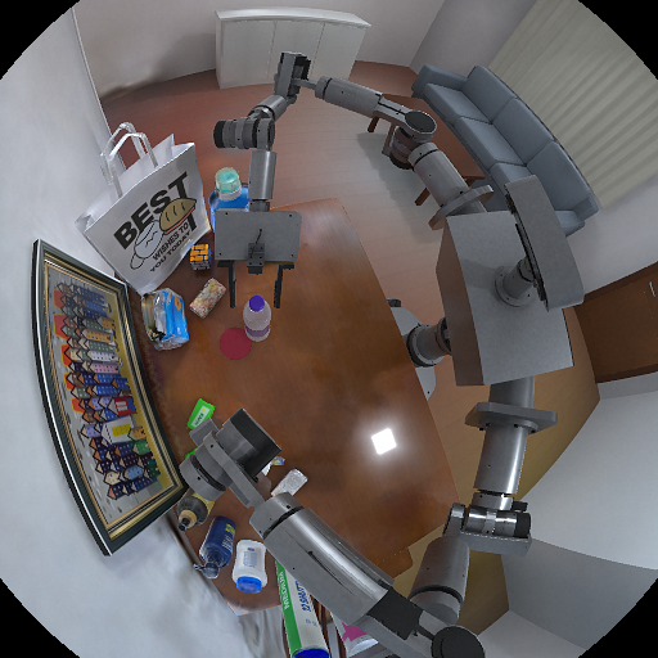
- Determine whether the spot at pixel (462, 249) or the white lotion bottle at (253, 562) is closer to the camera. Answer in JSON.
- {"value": "spot at pixel (462, 249)"}
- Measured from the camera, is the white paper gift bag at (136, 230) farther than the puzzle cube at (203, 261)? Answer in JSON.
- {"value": false}
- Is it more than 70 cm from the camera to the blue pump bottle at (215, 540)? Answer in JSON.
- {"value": false}
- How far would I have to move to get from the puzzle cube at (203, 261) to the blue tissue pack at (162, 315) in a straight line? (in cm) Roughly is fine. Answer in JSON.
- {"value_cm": 19}
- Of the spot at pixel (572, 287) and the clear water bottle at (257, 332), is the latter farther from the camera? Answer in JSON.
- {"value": true}
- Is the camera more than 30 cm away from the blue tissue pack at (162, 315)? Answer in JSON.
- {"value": true}
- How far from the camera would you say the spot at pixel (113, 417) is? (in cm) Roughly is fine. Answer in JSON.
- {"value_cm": 47}
